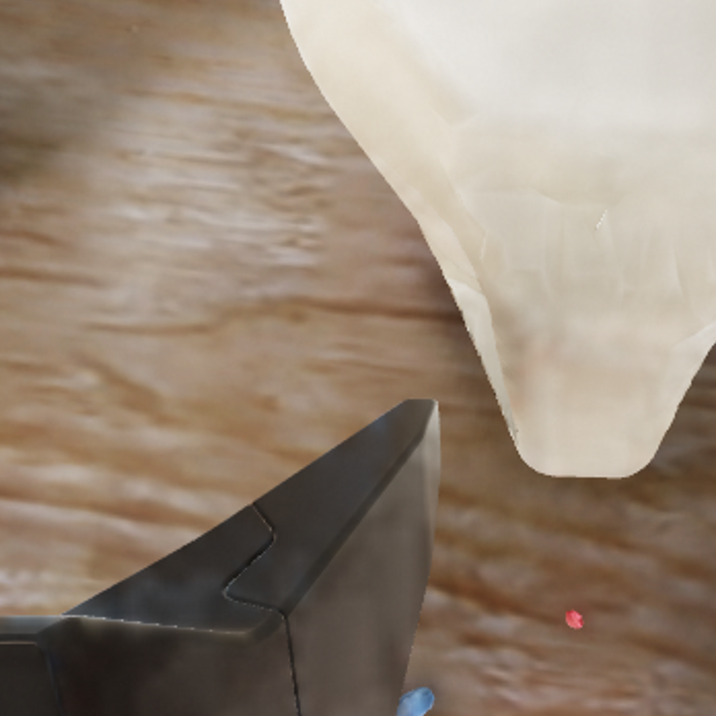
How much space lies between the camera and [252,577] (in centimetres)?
6.5

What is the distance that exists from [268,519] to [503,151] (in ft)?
0.13

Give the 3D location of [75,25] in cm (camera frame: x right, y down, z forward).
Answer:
(-6.2, -7.6, 20.0)

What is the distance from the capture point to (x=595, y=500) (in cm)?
17.3

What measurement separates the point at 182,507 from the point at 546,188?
5.30 inches

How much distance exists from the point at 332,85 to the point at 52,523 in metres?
0.14

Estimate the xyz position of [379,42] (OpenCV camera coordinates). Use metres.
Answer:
(0.002, -0.031, 0.080)

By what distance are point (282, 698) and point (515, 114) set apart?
0.05 meters

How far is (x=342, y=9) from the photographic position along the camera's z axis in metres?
0.08

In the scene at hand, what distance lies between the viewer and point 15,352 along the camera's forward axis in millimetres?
200

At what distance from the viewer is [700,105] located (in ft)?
0.24

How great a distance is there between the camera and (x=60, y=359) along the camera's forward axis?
0.20 meters

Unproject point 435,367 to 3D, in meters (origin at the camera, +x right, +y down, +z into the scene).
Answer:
(0.018, 0.002, 0.181)

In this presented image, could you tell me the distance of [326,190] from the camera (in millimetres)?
187

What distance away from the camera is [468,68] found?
0.08 meters

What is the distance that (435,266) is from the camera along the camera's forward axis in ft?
0.60
